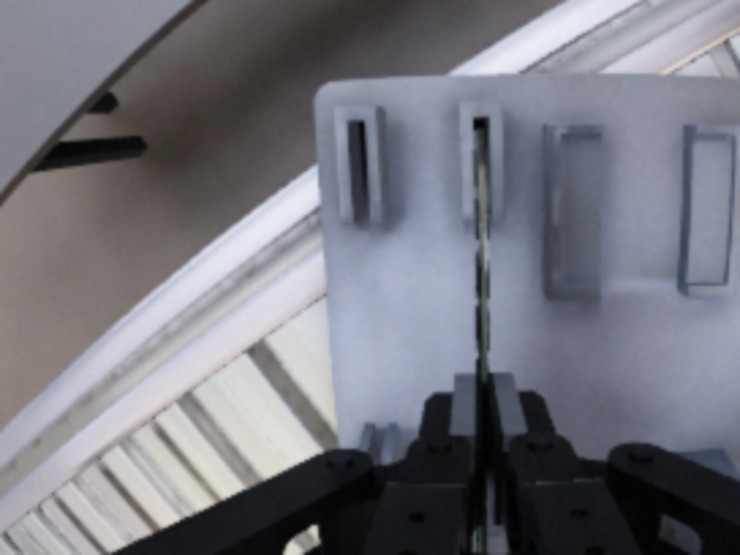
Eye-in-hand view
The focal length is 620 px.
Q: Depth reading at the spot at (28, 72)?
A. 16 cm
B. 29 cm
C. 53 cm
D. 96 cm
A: C
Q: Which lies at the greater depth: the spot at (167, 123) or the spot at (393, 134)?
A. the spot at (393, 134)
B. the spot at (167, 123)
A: B
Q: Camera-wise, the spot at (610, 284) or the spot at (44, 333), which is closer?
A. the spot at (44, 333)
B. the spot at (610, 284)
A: B
